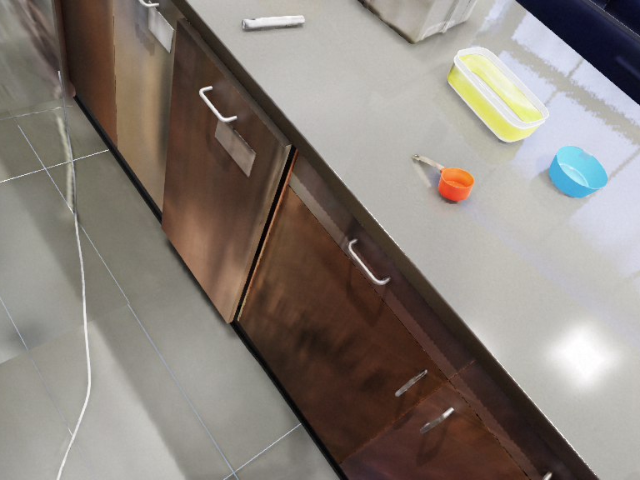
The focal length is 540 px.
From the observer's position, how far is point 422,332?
97.7cm

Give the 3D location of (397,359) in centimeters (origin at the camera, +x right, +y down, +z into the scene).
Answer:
(15.6, 23.9, 107.1)

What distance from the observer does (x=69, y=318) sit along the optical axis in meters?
1.606

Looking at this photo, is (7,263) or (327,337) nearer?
(327,337)

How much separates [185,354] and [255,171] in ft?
2.462

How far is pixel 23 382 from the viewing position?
4.837 feet

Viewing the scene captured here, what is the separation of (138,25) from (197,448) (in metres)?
1.147

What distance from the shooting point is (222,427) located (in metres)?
1.551

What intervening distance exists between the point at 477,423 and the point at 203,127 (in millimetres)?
862

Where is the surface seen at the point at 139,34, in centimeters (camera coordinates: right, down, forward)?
(-47.0, -53.5, 140.3)

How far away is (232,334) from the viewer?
1721 mm

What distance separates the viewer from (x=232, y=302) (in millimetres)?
1540

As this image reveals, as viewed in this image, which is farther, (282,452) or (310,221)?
(282,452)

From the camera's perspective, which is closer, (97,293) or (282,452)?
(282,452)

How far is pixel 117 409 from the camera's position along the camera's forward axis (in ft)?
4.924

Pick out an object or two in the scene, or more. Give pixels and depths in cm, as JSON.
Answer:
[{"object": "small blue bowl", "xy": [575, 162], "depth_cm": 116.3}, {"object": "yellow plastic container", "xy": [476, 67], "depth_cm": 125.2}, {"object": "cabinet door", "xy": [234, 154], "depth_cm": 118.6}, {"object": "small orange measuring cup", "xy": [455, 188], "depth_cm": 97.1}]

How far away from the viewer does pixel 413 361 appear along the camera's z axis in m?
1.032

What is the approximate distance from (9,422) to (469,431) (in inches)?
46.18
